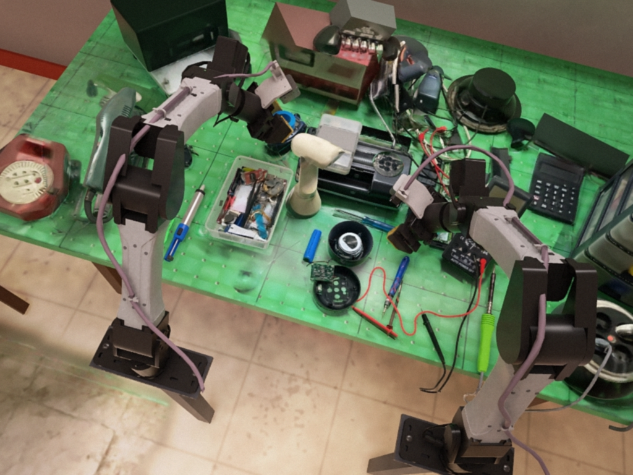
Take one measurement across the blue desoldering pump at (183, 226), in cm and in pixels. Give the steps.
Physical span ≈ 18.0 cm
Endpoints: (166, 260), (202, 189)
Apparent span = √((202 - 166)² + (260 - 189)²) = 80 px
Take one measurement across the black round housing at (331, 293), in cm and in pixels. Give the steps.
Physical span ≈ 10.4 cm
Endpoints: (318, 304), (356, 275)
Apparent span = √((356 - 318)² + (304 - 275)²) = 48 px
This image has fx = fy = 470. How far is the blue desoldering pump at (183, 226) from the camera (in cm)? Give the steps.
Distance = focal length × physical span / apparent span = 470 × 18.0 / 80 = 105.8 cm
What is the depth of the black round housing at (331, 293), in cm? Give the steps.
Distance = focal length × physical span / apparent span = 470 × 10.4 / 48 = 101.8 cm
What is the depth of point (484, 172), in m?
0.803
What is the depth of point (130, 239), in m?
0.672
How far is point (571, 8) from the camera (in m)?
1.316
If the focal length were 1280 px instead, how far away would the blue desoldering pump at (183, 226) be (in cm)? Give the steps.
Distance = focal length × physical span / apparent span = 1280 × 18.0 / 80 = 288.0 cm
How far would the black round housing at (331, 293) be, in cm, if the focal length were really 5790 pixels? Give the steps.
Distance = focal length × physical span / apparent span = 5790 × 10.4 / 48 = 1254.5 cm
